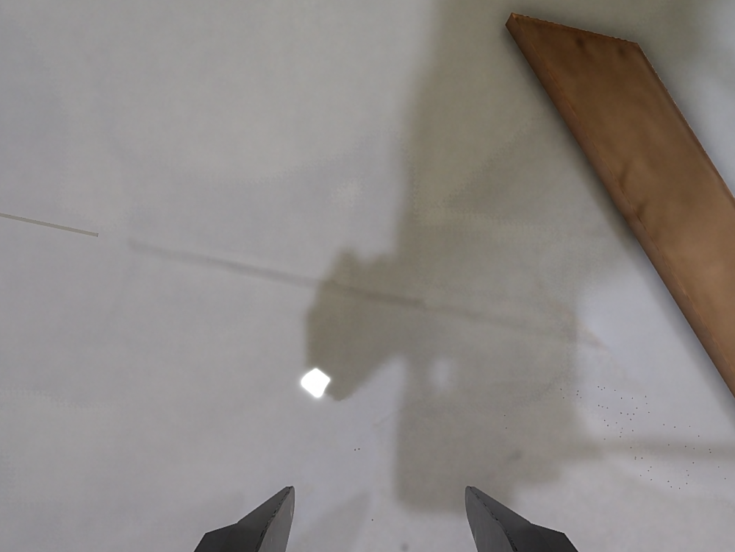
camera depth of the point at (623, 264):
17.1 cm
depth reading for the point at (52, 267):
17.6 cm
depth of the short brown wood strip located at (695, 231):
16.1 cm
range the point at (278, 445) to the short brown wood strip located at (695, 231):
17.5 cm
the point at (134, 52) z-depth:
17.3 cm
Distance (the point at (503, 140), the point at (623, 264)):
6.6 cm
camera depth of the point at (278, 445):
17.6 cm
